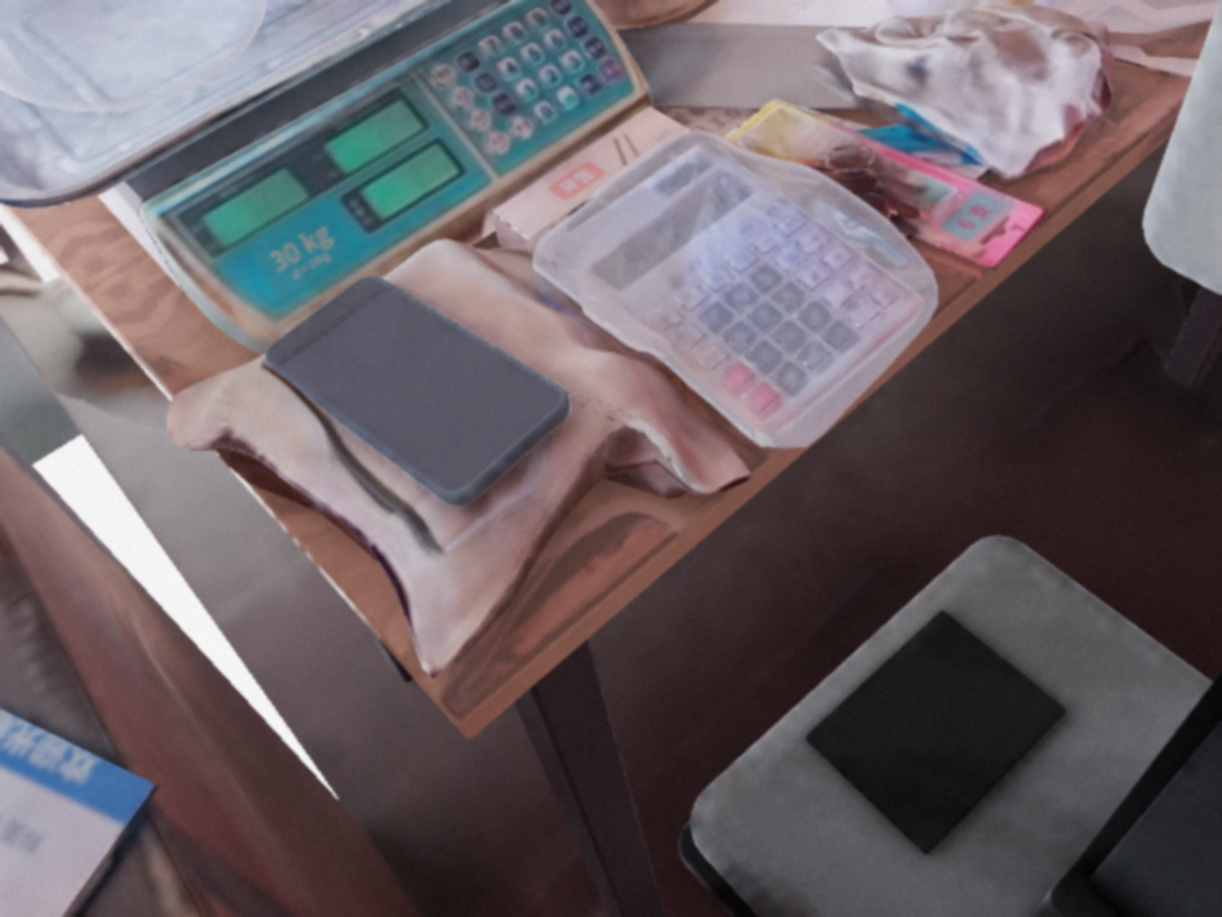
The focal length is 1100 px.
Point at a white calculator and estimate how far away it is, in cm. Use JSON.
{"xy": [656, 263], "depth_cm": 57.6}
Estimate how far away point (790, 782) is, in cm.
102.7
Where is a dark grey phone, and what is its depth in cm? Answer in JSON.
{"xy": [416, 357], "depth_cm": 51.7}
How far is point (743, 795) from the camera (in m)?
1.025
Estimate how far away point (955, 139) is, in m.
0.639
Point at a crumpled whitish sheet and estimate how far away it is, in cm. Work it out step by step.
Location: (1033, 94)
Endpoints: (870, 107), (1113, 79)
Size in the image = √((1113 - 870)² + (107 - 79)²) = 245 px
Physical size ≈ 13.8 cm
Distance = focal length · physical size / size in the image = 1100 · 13.8 / 245 = 62.0 cm
